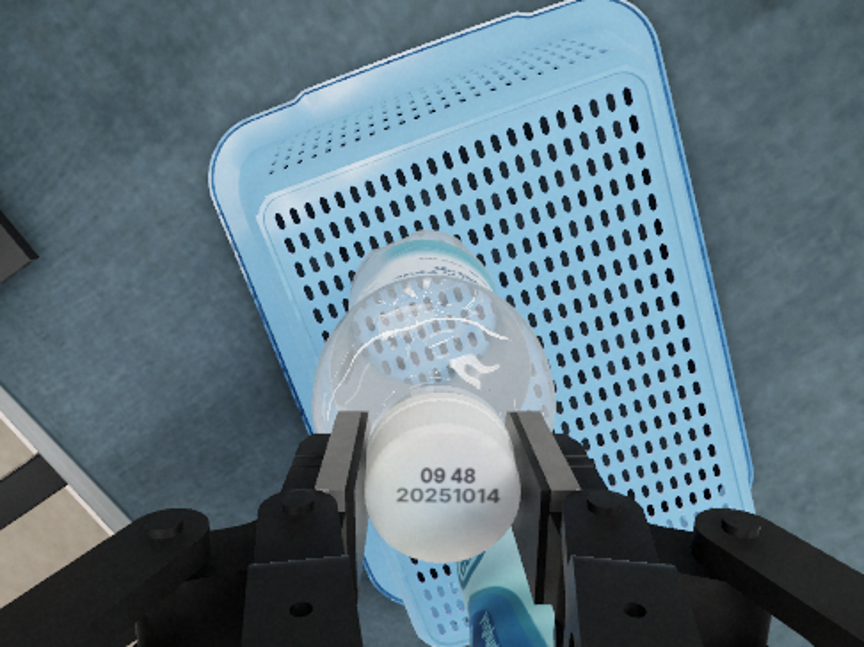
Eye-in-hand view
Please find the distance between the blue basket near [621, 27] and the gripper's fingertips. Round it. Write numbers in words.
thirty-two centimetres

